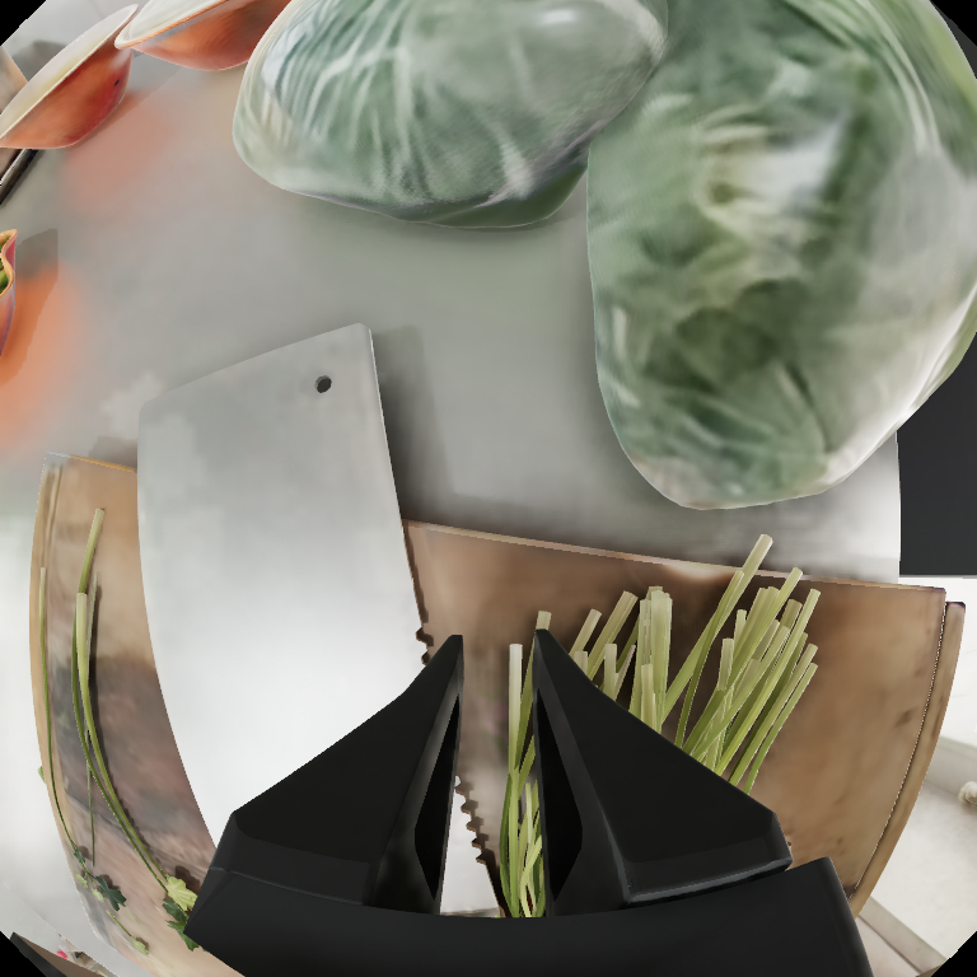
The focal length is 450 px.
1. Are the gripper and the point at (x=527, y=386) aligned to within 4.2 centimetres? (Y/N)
N
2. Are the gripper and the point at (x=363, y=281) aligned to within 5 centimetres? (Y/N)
N
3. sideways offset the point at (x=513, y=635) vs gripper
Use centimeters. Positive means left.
-0.4
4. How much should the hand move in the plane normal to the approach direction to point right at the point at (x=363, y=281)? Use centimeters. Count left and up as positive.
[5.6, 9.3]
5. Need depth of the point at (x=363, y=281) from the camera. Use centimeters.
16.7
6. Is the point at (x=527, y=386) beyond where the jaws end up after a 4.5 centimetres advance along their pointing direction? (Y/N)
Y
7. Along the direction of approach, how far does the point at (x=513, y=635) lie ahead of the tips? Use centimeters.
1.3
